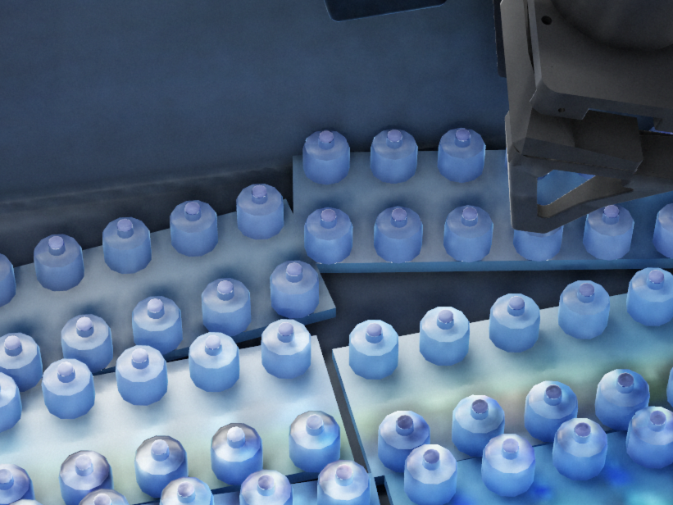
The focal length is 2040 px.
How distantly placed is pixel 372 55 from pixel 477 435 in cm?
17.1

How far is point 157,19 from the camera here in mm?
789

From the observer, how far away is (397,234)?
80.6 cm

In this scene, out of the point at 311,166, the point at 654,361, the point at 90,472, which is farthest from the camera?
the point at 311,166

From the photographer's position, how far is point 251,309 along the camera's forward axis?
0.80 m

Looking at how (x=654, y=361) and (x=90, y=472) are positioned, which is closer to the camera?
(x=90, y=472)

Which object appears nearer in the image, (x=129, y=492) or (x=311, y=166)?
(x=129, y=492)

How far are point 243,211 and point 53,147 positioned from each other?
82mm

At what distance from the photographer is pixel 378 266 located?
0.82 m

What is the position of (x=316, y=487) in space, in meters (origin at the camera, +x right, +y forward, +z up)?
(-0.007, 0.742, -0.086)

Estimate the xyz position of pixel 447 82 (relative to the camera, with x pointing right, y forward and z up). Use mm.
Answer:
(46, 842, 70)

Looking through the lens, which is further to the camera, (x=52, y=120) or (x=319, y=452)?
(x=52, y=120)

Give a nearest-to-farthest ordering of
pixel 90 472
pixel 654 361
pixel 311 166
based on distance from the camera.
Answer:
pixel 90 472
pixel 654 361
pixel 311 166

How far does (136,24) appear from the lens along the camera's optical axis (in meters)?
0.79

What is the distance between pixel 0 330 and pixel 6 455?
0.06 m

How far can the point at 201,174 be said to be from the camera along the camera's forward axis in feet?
2.79

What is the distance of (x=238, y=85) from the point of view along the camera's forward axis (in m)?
0.82

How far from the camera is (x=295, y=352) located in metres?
0.77

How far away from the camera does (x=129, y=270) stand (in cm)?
80.9

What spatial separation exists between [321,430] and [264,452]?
26 millimetres

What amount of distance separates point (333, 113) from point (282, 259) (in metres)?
0.07

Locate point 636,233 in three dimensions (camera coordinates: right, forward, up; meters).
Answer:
(0.121, 0.826, 0.008)

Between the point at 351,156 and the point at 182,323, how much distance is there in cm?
11.2
